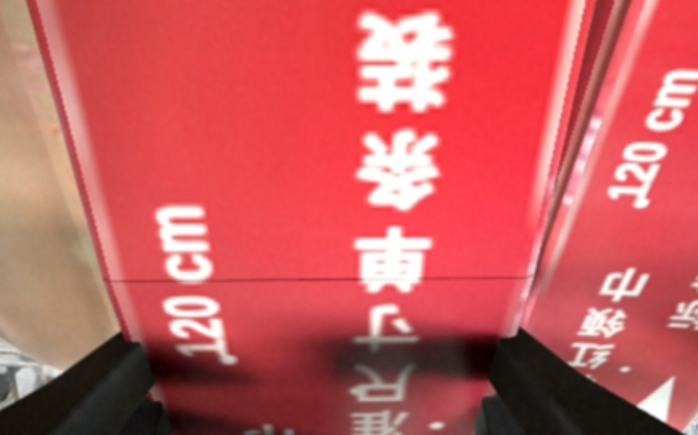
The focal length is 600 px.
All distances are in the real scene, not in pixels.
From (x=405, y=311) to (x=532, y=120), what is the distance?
3.4 centimetres

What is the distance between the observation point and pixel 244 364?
9.8cm

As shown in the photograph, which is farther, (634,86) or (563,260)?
(563,260)

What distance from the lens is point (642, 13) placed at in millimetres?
94

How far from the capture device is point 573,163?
0.118 meters

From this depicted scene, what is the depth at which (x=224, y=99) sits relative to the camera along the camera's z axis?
6.9 centimetres

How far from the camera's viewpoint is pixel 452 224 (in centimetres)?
8.0

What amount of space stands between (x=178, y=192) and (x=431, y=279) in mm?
36

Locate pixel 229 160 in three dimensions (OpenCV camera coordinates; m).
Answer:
(-0.015, -0.007, 0.074)

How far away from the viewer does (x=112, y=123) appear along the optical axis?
0.231ft

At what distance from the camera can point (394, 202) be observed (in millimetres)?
78

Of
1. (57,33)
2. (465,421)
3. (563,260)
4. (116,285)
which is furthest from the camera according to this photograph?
(563,260)

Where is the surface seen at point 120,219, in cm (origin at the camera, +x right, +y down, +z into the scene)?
(-2.9, 0.0, 7.8)

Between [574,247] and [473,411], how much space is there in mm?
45

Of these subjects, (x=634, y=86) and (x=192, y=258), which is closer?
(x=192, y=258)

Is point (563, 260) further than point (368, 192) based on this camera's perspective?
Yes

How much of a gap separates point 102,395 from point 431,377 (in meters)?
0.051

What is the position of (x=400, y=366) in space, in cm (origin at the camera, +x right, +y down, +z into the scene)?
(0.8, 2.4, 9.9)

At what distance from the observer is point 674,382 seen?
167 millimetres

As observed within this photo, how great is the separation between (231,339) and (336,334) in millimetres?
16

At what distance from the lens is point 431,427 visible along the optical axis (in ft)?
0.367

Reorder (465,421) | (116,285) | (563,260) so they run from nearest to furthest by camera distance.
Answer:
(116,285)
(465,421)
(563,260)

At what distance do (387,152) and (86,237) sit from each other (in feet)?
0.443
